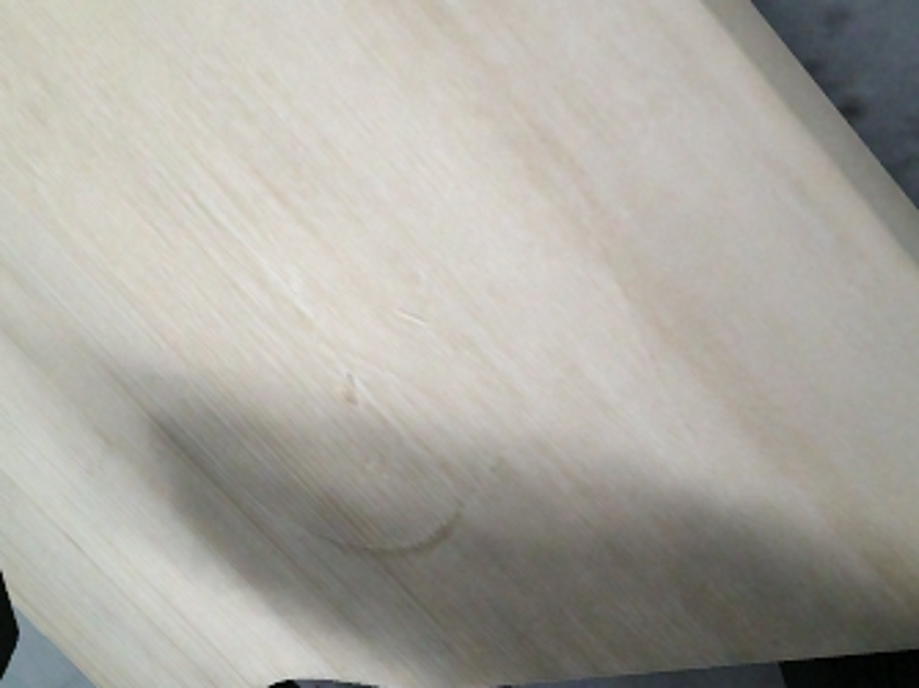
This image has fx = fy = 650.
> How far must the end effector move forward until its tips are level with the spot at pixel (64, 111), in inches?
0.5 in
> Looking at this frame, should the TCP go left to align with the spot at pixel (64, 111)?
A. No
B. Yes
B. Yes
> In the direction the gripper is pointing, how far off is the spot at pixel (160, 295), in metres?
0.014 m
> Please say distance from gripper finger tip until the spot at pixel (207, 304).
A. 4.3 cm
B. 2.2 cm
A. 4.3 cm
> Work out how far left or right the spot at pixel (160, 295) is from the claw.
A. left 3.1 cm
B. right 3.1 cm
A. left 3.1 cm
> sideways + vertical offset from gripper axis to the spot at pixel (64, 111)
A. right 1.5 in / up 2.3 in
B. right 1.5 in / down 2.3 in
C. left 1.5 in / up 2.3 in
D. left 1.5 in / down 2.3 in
C. left 1.5 in / up 2.3 in
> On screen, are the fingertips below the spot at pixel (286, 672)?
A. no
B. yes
A. no
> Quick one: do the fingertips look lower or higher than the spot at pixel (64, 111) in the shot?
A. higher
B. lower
B. lower
